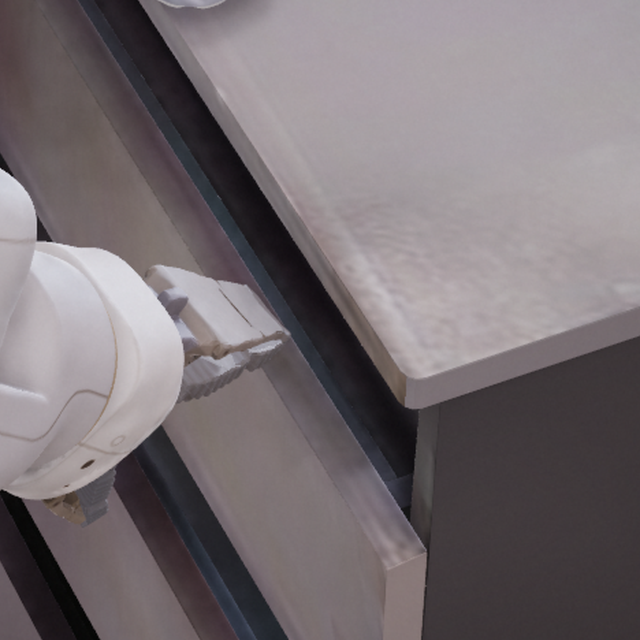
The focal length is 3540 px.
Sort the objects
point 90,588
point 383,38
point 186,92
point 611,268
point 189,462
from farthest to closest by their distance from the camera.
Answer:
point 90,588, point 186,92, point 189,462, point 383,38, point 611,268

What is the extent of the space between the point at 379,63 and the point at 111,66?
0.663 feet

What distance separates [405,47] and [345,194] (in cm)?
9.4

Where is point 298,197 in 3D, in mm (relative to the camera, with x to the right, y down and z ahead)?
(-9, -50, 1443)

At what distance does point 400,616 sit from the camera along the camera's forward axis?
148.1cm

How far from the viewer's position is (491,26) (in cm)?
151.9

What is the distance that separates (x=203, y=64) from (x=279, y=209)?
0.266 feet

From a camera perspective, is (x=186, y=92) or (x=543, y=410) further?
(x=186, y=92)

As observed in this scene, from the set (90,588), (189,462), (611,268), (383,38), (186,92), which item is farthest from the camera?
(90,588)

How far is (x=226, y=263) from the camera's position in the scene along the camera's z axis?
1.573m

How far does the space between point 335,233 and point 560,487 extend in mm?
146

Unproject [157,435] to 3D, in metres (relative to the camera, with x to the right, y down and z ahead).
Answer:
(-0.092, 0.066, 2.012)

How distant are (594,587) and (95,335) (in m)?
0.340

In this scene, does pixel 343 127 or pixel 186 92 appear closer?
pixel 343 127

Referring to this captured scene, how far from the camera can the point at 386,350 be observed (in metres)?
1.387

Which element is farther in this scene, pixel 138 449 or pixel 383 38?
pixel 138 449

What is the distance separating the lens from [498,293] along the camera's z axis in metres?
1.409

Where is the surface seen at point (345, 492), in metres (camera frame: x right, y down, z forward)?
(0.011, 0.072, 1.481)

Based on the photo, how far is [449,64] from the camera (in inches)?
59.11

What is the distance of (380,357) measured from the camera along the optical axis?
1.395 metres

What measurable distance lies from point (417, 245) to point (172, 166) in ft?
0.723

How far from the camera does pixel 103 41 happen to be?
5.487 ft

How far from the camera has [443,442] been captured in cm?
141.5
